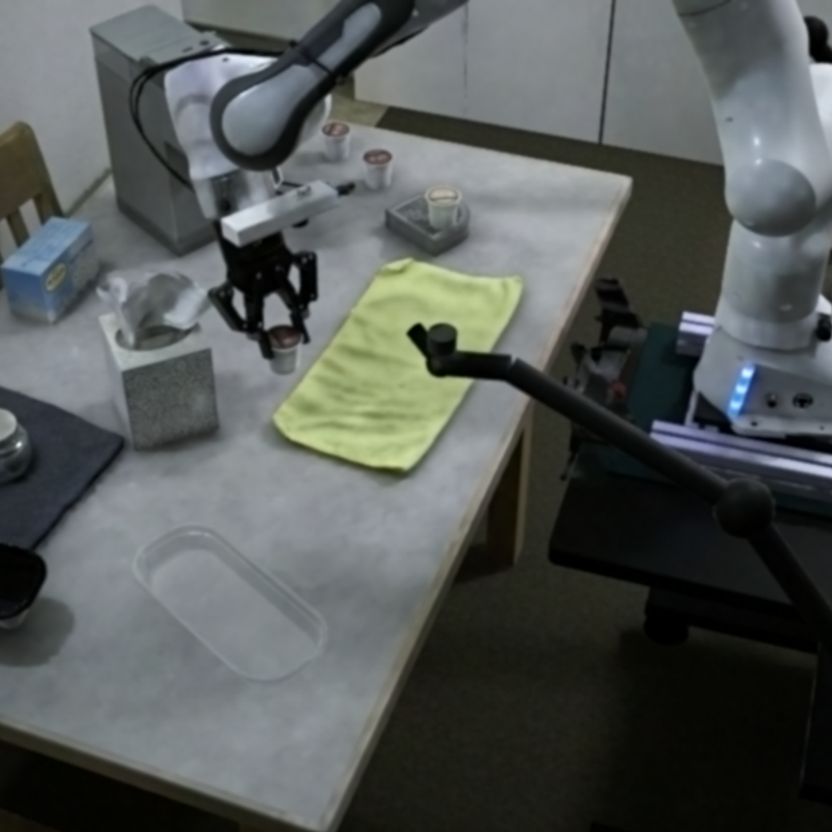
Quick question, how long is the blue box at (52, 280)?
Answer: 16cm
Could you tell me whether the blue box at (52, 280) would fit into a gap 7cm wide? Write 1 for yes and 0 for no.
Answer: 0
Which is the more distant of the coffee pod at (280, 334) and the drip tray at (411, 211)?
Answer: the drip tray
